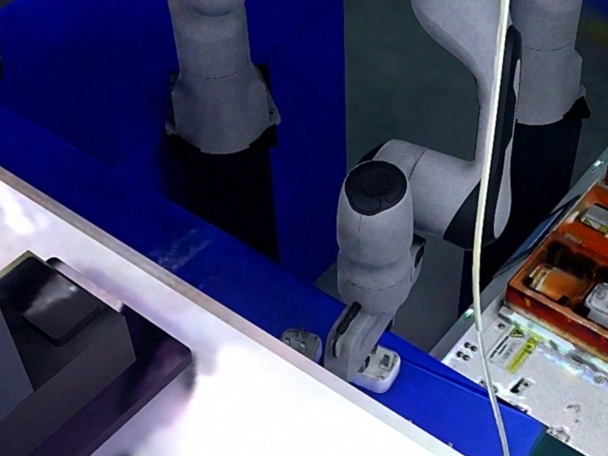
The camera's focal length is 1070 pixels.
Answer this for the image: pixel (x=189, y=166) closer to the camera than the hose at (x=483, y=192)? (yes/no)

no

How big is the depth gap between pixel (x=184, y=221) and pixel (x=362, y=198)? Reply in plain English.

Approximately 0.46 m.

If you measured from the camera, would pixel (x=305, y=28) or pixel (x=398, y=301) be closer? Reply in plain English.

pixel (x=398, y=301)

Pixel (x=579, y=292) is how far from the camera? Reply in plain English.

It's 1.50 m away.

